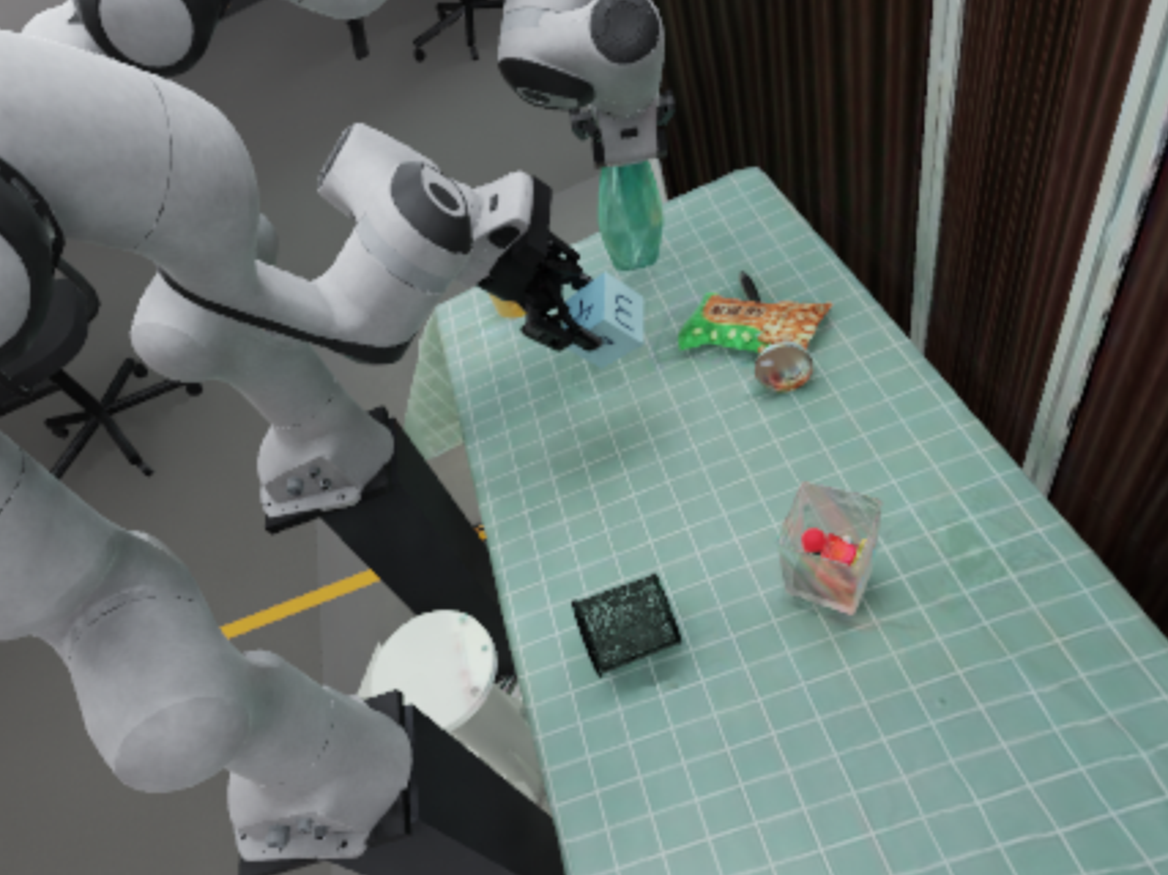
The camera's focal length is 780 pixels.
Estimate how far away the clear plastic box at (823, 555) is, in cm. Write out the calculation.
True size: about 12.7 cm
Endpoints: (809, 601), (846, 489)
Size in the image = sqrt((846 - 809)^2 + (601 - 489)^2) = 118 px
Distance = focal length * true size / size in the image = 780 * 12.7 / 118 = 83.9 cm
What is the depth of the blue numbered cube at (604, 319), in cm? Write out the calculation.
True size: about 10.9 cm
Endpoints: (604, 271), (604, 365)
Size in the image = 365 - 271 = 94 px
Distance = focal length * true size / size in the image = 780 * 10.9 / 94 = 90.4 cm
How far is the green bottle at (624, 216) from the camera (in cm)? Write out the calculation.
True size: about 9.1 cm
Endpoints: (599, 216), (661, 216)
Size in the image = 661 - 599 = 62 px
Distance = focal length * true size / size in the image = 780 * 9.1 / 62 = 114.5 cm
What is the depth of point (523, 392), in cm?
117.0
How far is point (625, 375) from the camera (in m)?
1.12
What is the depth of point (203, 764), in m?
0.56
